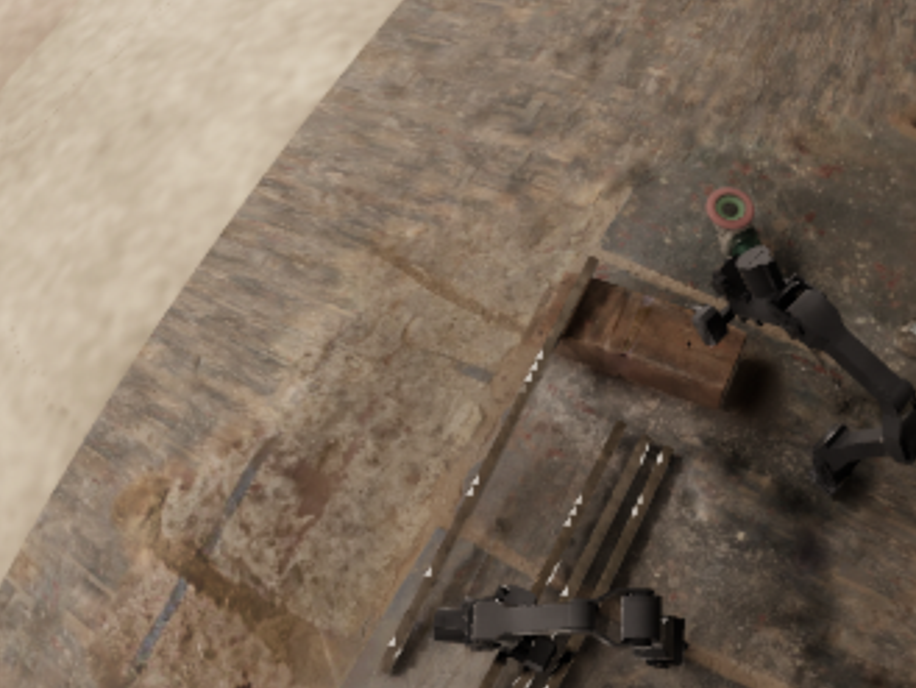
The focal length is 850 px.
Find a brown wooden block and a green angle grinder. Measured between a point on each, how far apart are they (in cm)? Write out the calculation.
Brown wooden block: pixel (622, 324), depth ~ 165.6 cm
Green angle grinder: pixel (741, 232), depth ~ 171.2 cm
Gap across the image ~ 33.7 cm
Depth gap = 171.2 - 165.6 = 5.6 cm
Straight-line distance = sqrt(gap across the image**2 + depth gap**2) = sqrt(33.7**2 + 5.6**2) = 34.2 cm
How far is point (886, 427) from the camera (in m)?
1.18
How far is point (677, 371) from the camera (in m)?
1.60
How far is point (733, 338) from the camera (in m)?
1.61
